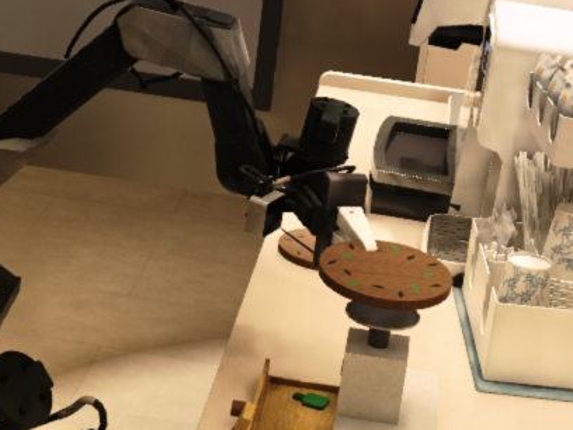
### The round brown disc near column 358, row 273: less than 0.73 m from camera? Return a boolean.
False

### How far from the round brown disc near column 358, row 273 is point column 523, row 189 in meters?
0.50 m.

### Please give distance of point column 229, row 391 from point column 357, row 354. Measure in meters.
0.21 m.

